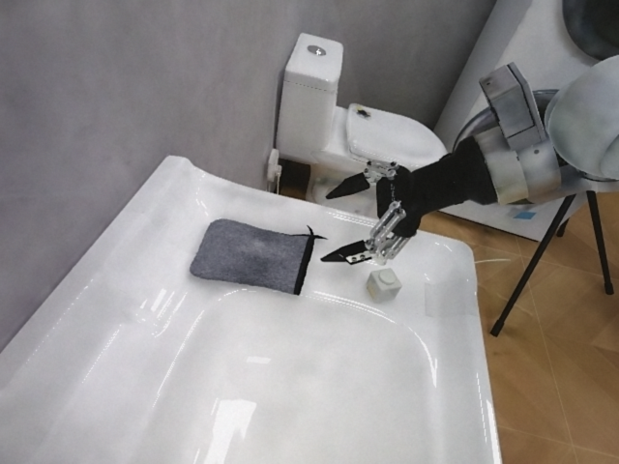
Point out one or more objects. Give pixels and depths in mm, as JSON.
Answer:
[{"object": "gray cloth", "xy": [221, 239], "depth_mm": 447}, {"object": "pale gray block", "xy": [383, 279], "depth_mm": 421}]

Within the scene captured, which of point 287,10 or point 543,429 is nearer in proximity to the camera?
point 287,10

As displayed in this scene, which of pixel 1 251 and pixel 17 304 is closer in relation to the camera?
pixel 1 251

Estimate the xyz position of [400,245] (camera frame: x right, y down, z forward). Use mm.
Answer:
(96, 14, 341)

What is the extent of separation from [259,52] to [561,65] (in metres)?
1.025

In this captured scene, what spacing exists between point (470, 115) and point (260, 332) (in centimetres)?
126.5

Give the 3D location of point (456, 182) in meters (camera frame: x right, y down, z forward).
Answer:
(0.141, -0.048, 0.314)

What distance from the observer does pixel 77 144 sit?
0.323 metres

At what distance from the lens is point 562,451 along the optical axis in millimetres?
1062

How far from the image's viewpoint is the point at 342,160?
4.041ft

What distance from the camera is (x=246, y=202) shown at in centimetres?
49.9

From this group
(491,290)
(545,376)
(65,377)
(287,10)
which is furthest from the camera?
(491,290)

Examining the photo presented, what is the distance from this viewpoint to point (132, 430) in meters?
0.326

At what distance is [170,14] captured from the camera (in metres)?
0.418

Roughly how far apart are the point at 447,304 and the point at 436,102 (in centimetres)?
177.8

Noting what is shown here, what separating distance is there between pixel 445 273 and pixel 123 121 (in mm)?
467

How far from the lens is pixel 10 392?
0.889 feet

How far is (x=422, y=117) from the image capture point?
198.9 cm
